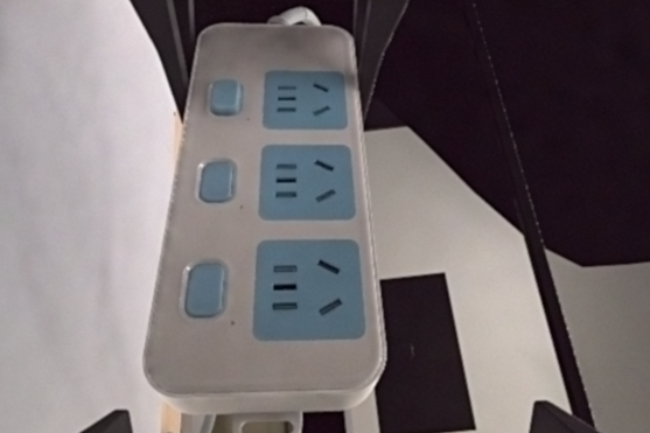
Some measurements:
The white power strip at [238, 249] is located 2.7 inches from the end effector's fingertips.
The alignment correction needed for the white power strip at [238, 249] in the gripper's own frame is 1.2 inches left and 0.6 inches up.
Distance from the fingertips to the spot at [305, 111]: 4.9 inches.
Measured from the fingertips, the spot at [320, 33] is 6.8 inches away.
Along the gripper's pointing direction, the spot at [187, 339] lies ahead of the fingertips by 1.4 inches.
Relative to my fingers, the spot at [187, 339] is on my left.
